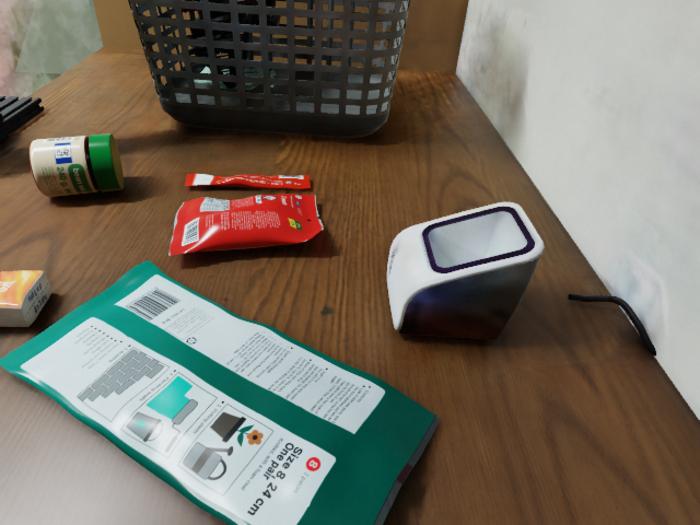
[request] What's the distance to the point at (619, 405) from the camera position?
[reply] The depth is 37.3 centimeters.
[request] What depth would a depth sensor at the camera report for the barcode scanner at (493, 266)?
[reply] It's about 37.3 centimeters away.
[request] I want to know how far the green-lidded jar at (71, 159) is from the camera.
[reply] About 53.7 centimeters.
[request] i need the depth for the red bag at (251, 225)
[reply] Depth: 49.3 centimeters.
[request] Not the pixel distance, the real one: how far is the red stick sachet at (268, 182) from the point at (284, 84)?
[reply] Roughly 17.0 centimeters in a straight line.
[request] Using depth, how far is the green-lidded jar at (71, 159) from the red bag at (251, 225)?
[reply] Roughly 22.4 centimeters in a straight line.
